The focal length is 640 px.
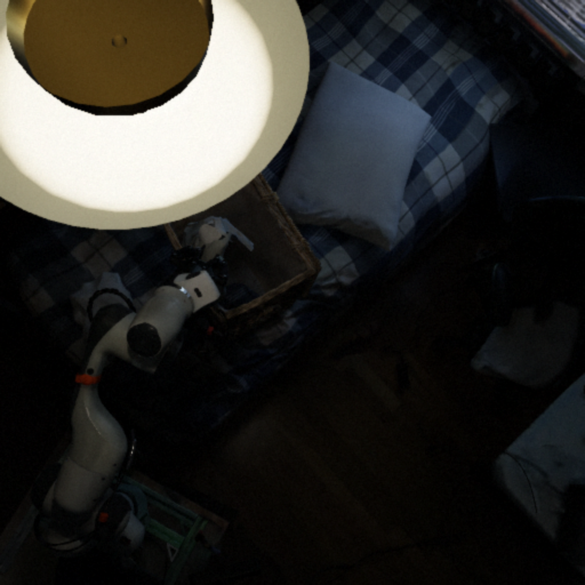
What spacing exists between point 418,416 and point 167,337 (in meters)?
1.962

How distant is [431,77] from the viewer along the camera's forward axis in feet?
8.476

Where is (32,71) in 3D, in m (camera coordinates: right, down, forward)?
(-0.194, -0.165, 0.475)

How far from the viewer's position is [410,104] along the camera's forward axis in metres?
2.432

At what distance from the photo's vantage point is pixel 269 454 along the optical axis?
283.3 cm

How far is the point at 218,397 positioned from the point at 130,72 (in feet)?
6.018

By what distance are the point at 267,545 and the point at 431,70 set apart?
2109 mm

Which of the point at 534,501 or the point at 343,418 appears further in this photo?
the point at 343,418

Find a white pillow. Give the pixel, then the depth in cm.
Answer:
[365,155], 234.0 cm

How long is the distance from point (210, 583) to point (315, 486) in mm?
1329

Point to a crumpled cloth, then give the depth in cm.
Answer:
[225, 227], 152.8 cm

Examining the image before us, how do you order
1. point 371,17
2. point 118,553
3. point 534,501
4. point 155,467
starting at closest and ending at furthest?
point 118,553
point 534,501
point 371,17
point 155,467

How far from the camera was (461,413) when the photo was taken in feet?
9.617

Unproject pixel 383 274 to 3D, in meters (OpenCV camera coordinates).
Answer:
(0.363, -0.071, 2.542)

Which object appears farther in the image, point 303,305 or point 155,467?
point 155,467

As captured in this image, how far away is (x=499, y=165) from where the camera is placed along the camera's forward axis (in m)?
2.549

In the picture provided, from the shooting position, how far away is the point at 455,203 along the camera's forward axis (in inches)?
102.39

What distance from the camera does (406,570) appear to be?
274.4 cm

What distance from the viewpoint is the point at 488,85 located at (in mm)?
2610
